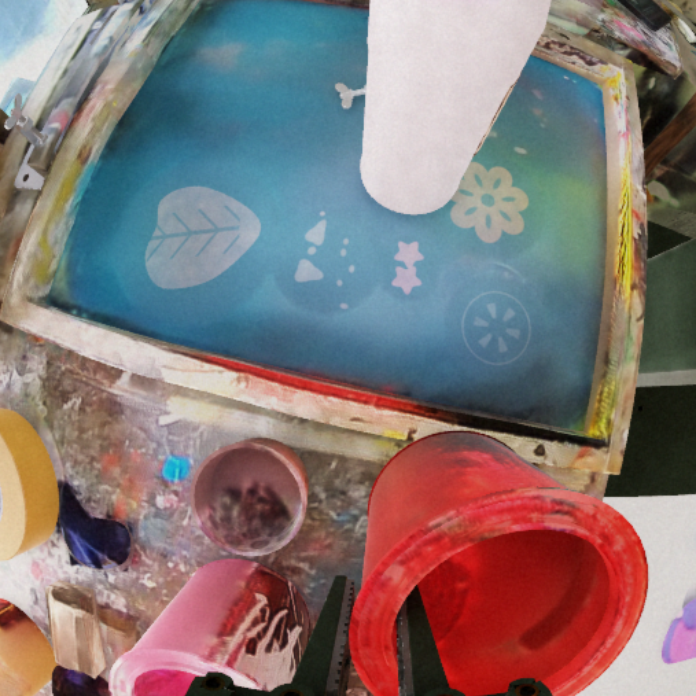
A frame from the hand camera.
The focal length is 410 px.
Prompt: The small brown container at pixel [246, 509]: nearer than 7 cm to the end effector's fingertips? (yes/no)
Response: no

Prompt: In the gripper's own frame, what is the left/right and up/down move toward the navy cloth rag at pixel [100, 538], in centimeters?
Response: 23.5 left / 5.8 down

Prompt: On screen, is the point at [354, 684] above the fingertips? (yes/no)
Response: no

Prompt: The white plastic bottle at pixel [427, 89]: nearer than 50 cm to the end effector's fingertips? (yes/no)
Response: yes

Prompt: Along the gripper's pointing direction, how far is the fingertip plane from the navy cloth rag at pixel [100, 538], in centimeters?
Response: 12.4

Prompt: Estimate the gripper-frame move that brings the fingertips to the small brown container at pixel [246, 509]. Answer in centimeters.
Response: 9.9 left / 1.2 down / 13.7 forward

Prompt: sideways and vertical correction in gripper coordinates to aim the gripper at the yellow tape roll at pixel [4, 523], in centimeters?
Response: 31.6 left / 5.0 down

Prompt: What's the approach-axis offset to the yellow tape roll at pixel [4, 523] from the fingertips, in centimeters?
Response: 7.8

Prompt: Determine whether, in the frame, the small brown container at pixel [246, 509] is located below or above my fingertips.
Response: above

